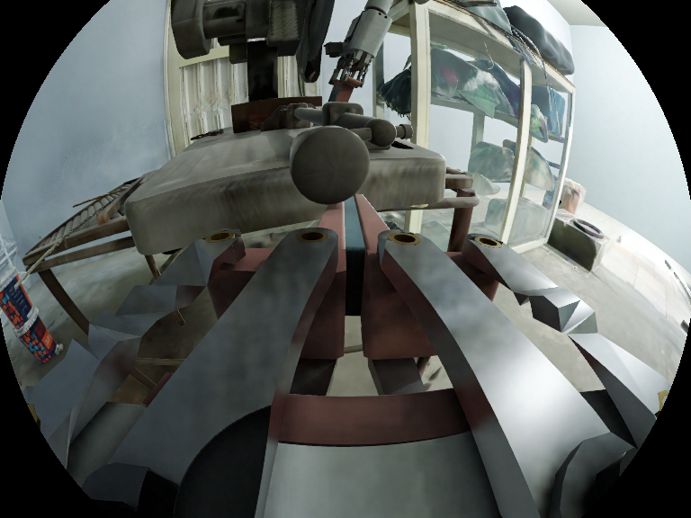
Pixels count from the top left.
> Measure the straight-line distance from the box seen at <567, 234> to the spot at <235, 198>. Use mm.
1803 mm
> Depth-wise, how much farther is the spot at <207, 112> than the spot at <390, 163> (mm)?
1010 mm
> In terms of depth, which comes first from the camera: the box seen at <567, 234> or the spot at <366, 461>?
The spot at <366, 461>
